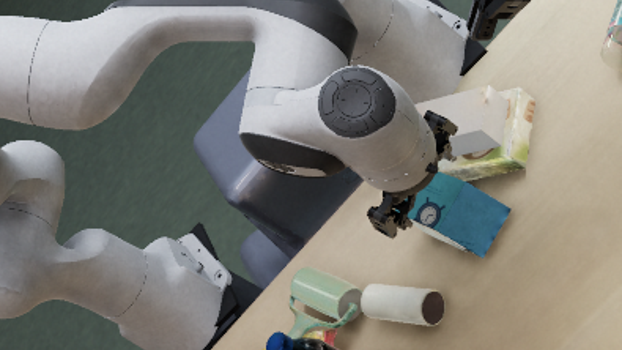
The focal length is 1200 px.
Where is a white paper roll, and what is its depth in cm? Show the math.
Position in the image: (391, 297)
Edges: (360, 298), (445, 309)
Size in pixels = sqrt((445 - 360)^2 + (309 - 298)^2) = 86 px
Actual size ≈ 10.7 cm
Depth = focal length * actual size / size in pixels = 1200 * 10.7 / 86 = 149.3 cm
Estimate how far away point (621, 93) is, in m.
1.407
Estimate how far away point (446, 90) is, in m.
1.610
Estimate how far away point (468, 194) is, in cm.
143.6
